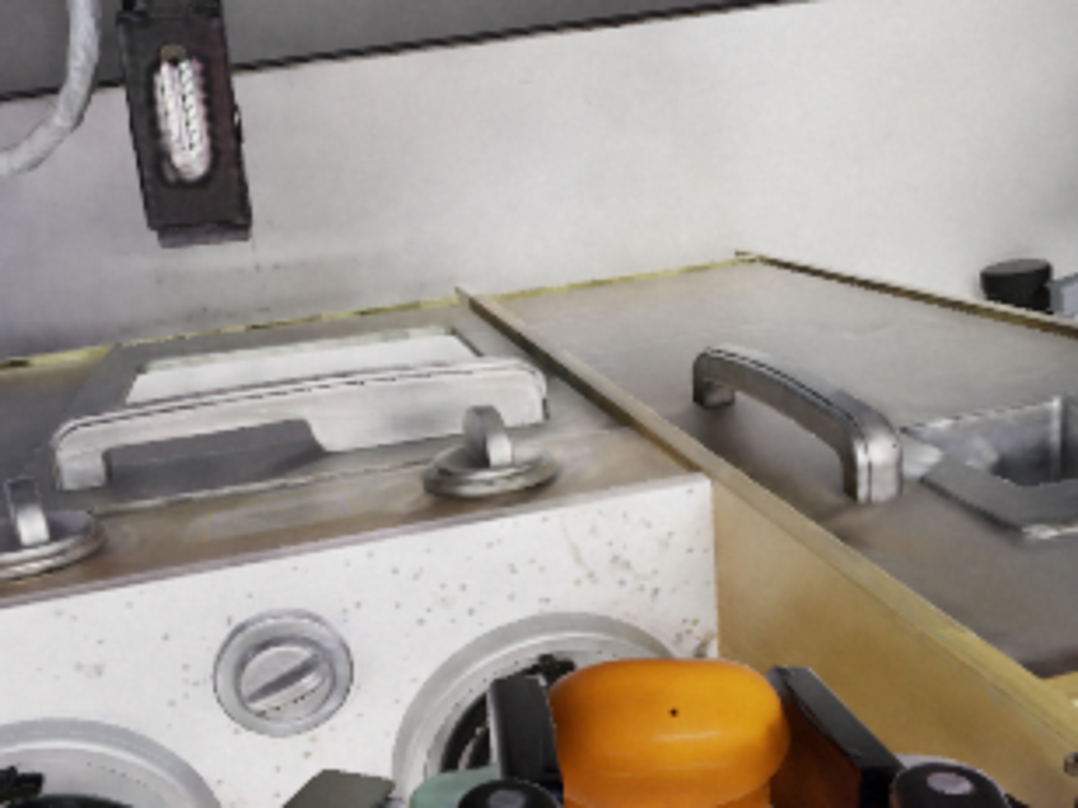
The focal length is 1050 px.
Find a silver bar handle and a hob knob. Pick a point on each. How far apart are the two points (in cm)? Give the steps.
Silver bar handle: pixel (292, 428), depth ≈ 60.7 cm
Hob knob: pixel (274, 666), depth ≈ 39.3 cm
Offset in the image plane ≈ 10.2 cm
Depth offset = 60.7 - 39.3 = 21.4 cm
Distance = sqrt(offset in the image plane^2 + depth offset^2) = sqrt(10.2^2 + 21.4^2) = 23.7 cm
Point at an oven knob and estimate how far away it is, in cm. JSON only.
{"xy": [61, 533], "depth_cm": 41.6}
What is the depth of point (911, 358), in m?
0.578
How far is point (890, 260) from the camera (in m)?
1.029
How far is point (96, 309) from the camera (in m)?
0.895
